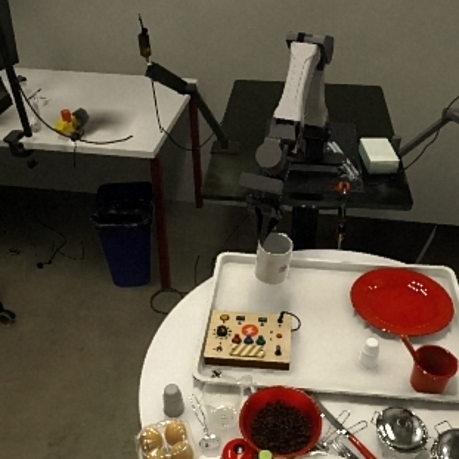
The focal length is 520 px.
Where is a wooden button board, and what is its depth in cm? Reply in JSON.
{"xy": [229, 343], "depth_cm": 120.0}
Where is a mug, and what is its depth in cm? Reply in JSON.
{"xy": [276, 260], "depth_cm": 120.7}
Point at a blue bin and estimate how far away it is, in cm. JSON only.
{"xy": [124, 202], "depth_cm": 235.2}
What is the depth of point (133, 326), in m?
2.290
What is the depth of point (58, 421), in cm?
192.1
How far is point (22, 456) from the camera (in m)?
1.811
